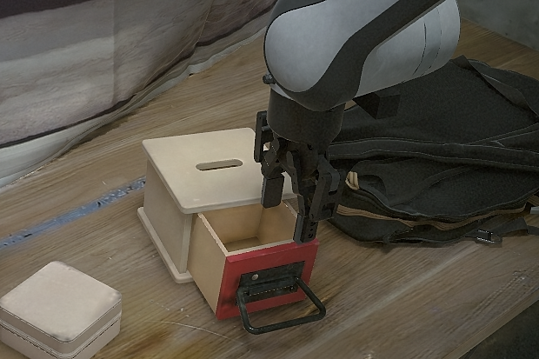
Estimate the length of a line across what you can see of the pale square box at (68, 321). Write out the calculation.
Real size ~ 11.6 cm
Edges: (13, 289), (106, 344)
Apparent size = sqrt((106 - 13)**2 + (344 - 289)**2) = 108 px
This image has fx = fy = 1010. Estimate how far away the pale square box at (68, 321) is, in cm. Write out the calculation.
Distance from the camera = focal length * real size / apparent size = 1010 * 11.6 / 108 = 108.5 cm
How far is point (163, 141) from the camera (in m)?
1.244
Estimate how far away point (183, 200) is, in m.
1.143
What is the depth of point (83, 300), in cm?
107.5
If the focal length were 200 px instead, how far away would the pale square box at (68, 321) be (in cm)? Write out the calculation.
Distance from the camera = focal length * real size / apparent size = 200 * 11.6 / 108 = 21.5 cm
